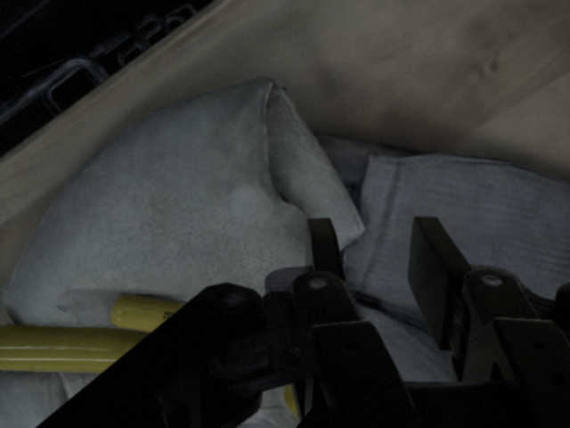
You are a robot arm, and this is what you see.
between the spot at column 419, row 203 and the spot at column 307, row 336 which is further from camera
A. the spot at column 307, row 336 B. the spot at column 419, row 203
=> B
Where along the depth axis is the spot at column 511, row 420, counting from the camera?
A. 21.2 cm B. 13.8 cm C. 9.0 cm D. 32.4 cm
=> C
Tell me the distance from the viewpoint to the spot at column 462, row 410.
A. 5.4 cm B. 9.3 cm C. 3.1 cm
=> B
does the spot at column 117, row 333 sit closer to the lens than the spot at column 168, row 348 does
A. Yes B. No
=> B
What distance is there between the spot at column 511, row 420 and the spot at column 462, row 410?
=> 0.7 cm
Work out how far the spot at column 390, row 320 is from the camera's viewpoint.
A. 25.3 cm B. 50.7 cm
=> A
